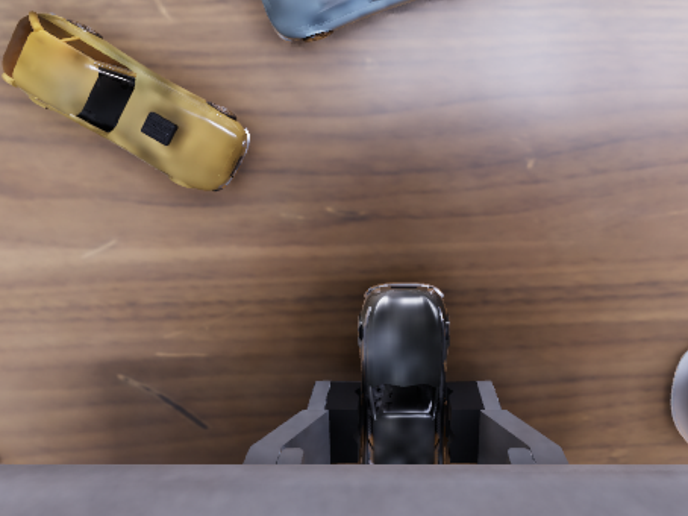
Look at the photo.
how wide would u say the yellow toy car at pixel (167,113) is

around 0.025 m

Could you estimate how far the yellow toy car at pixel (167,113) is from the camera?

around 0.143 m

